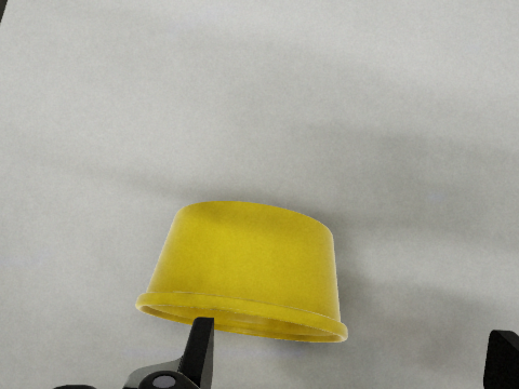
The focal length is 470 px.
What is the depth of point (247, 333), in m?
0.234
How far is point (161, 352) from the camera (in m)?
0.238
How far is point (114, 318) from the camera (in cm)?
24.2
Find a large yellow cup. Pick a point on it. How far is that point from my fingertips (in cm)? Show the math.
Where the fingertips would meet: pixel (340, 331), depth ~ 16.3 cm
Large yellow cup: pixel (204, 260), depth ~ 16.9 cm
Ahead = object depth - fingertip depth = 16.9 - 16.3 = 0.6 cm
Right of the fingertips ~ -4.7 cm
Down from the fingertips ~ -2.3 cm
Distance = sqrt(ahead**2 + right**2 + down**2) = sqrt(0.6**2 + (-4.7)**2 + (-2.3)**2) = 5.3 cm
